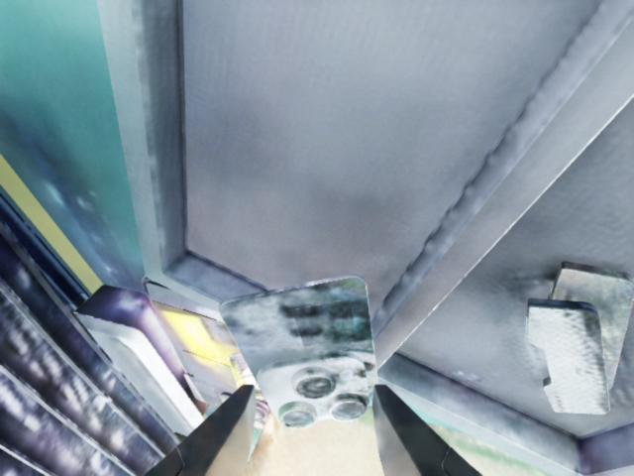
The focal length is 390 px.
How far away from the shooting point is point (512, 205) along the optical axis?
9.2 centimetres

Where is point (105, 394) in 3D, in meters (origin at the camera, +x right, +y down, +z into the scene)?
(-0.107, 0.079, 0.195)

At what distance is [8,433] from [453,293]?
0.577 feet

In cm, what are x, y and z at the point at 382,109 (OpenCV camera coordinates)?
(1.8, -3.5, 10.6)

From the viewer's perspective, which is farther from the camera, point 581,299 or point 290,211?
point 290,211

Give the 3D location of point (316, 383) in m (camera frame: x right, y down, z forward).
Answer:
(0.000, 0.045, 0.119)

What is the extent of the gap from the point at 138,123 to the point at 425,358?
15.0cm

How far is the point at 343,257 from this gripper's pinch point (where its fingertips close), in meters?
0.051

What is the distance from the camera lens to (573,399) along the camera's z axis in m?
0.144

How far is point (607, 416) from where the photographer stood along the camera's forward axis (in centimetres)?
15.8

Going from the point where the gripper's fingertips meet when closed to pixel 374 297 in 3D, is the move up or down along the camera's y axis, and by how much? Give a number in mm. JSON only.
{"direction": "up", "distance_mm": 26}

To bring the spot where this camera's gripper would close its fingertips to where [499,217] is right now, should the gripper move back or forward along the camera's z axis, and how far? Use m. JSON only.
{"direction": "back", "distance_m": 0.033}

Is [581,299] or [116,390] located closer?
[581,299]

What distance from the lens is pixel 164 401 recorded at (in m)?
0.277

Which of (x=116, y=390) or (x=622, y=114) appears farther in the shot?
(x=116, y=390)

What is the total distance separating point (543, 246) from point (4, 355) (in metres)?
0.191

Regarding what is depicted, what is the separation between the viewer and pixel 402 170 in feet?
0.383

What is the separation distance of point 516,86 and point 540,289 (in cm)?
6.9

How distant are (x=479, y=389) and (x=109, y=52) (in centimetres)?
19.2

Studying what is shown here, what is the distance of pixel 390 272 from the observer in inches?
5.83

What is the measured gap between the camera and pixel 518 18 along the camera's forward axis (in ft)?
0.269

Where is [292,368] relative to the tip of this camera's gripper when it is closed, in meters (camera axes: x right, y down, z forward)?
(-0.007, -0.011, -0.011)

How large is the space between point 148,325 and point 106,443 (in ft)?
0.227

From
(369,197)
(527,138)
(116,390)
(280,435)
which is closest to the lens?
(527,138)

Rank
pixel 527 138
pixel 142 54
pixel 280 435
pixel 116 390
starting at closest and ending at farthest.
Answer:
pixel 527 138 < pixel 142 54 < pixel 116 390 < pixel 280 435

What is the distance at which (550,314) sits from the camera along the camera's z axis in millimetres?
121

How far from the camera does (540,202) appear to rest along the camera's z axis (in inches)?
4.23
